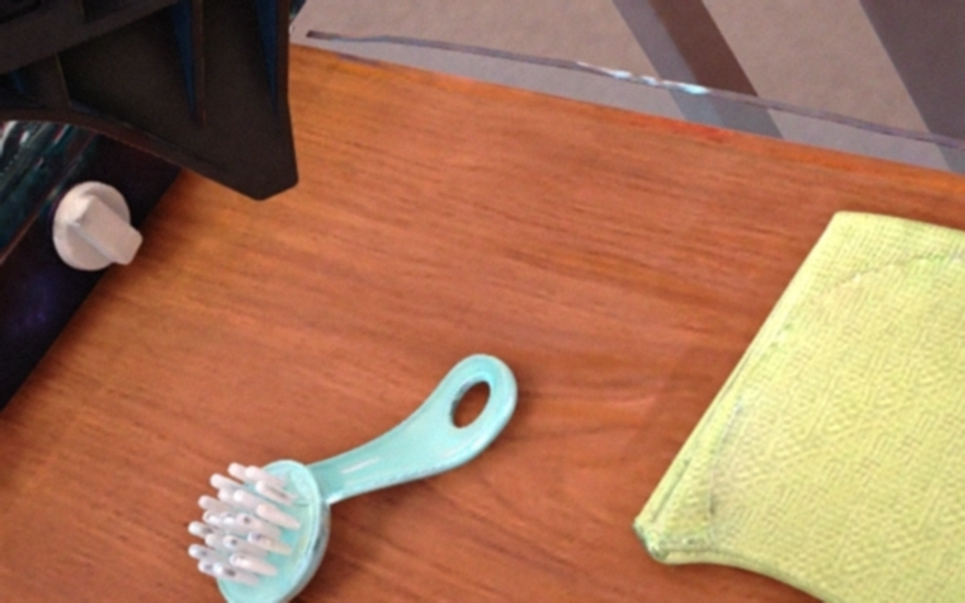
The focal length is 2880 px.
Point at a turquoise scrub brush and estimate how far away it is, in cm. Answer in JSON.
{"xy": [284, 555], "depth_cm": 75.1}
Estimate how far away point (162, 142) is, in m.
0.69
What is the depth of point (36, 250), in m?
0.86
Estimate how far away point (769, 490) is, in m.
0.70
